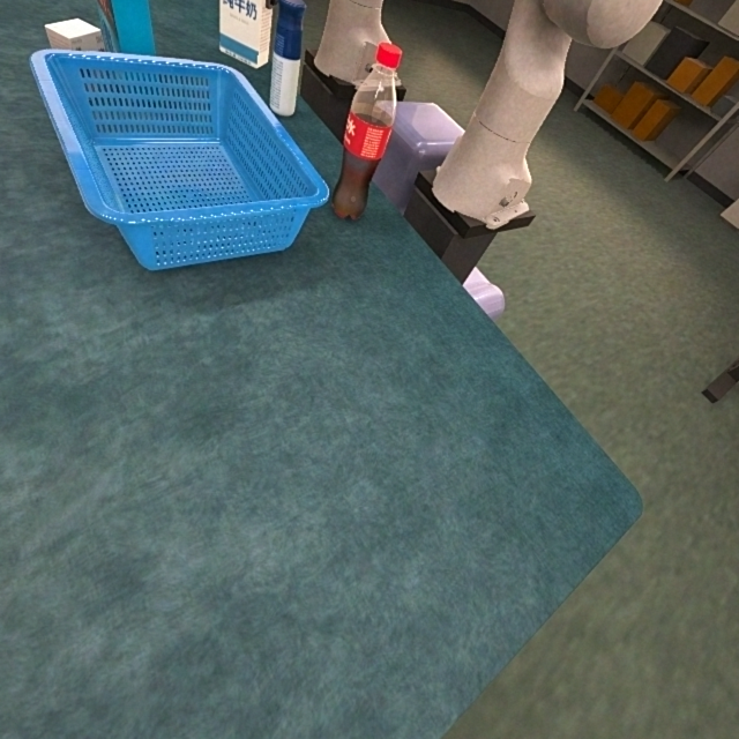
width across the cola bottle at (358,155): 6.0cm
the white milk carton at (236,32) z-depth: 58.1cm
